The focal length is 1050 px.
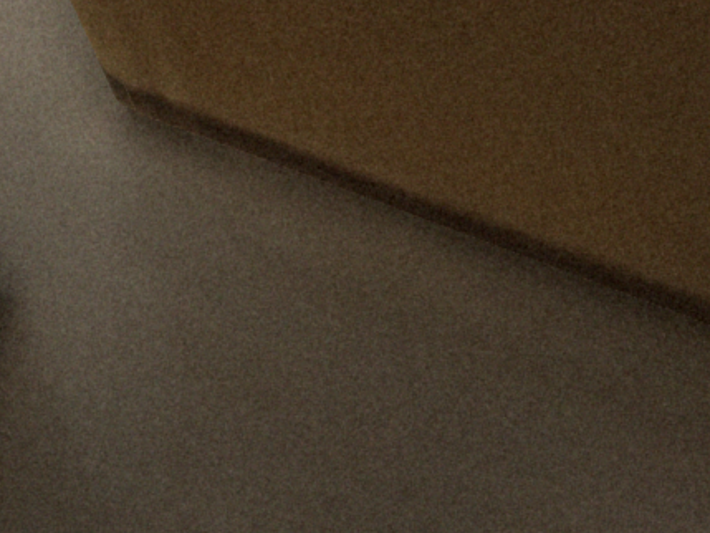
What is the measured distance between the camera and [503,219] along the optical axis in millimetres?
119

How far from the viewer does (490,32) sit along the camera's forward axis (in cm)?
8.6

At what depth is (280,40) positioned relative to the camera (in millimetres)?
100

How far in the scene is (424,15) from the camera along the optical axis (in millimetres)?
87
